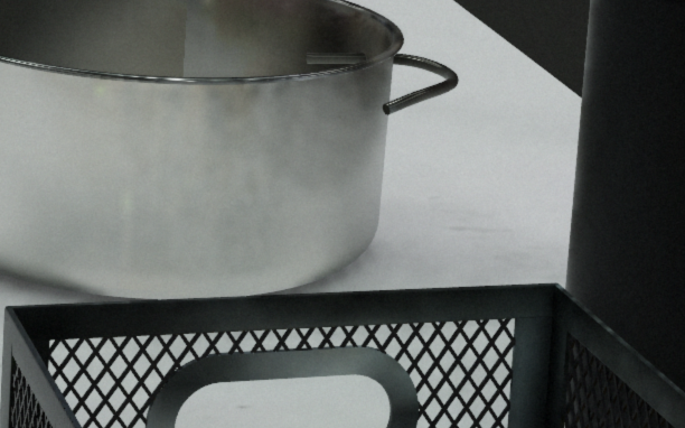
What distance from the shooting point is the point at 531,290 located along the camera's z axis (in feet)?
1.519

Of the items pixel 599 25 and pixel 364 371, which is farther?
pixel 599 25

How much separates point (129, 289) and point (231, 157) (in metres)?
0.039

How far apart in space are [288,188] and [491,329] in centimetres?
5.8

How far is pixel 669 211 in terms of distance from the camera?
0.486 meters

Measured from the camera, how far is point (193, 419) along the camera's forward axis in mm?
550

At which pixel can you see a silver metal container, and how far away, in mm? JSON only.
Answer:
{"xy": [91, 142], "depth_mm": 607}

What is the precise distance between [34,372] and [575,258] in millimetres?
138

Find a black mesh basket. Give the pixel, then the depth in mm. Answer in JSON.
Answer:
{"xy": [24, 373], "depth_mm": 421}

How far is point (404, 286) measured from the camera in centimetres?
64.9

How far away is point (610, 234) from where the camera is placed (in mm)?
499

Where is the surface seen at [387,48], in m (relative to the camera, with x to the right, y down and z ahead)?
(0.011, -0.040, 0.646)

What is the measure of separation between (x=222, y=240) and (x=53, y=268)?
4.0 cm

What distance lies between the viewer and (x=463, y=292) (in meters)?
0.459

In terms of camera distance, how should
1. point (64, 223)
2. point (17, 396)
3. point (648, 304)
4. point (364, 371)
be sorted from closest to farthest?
point (17, 396) → point (364, 371) → point (648, 304) → point (64, 223)

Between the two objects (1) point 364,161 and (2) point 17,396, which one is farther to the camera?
(1) point 364,161

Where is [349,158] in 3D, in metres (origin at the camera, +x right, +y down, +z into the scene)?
(0.002, -0.013, 0.635)

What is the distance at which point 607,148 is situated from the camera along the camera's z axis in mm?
497

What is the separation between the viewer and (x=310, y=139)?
622mm
